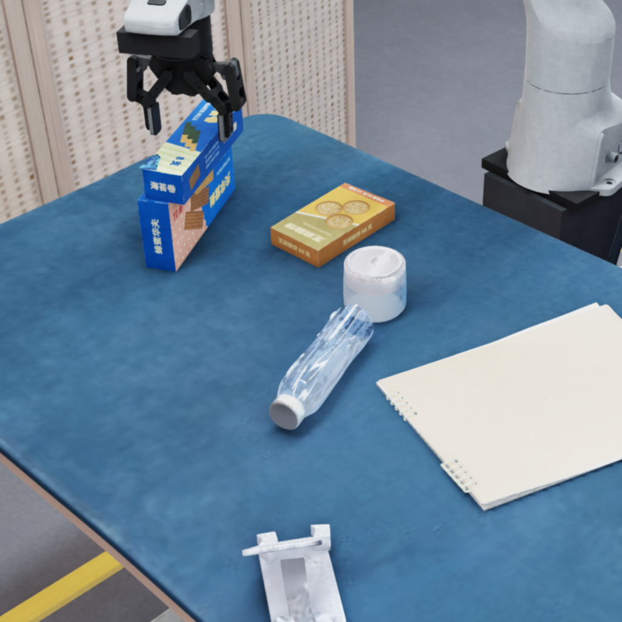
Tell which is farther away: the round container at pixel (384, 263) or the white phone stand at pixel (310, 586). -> the round container
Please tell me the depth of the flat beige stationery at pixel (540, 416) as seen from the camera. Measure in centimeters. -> 121cm
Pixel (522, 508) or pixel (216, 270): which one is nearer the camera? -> pixel (522, 508)
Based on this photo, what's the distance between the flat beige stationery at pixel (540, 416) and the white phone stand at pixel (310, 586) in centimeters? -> 32cm
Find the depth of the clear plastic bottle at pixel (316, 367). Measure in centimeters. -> 122cm
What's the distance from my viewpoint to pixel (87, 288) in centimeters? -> 144cm
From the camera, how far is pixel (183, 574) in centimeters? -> 106cm
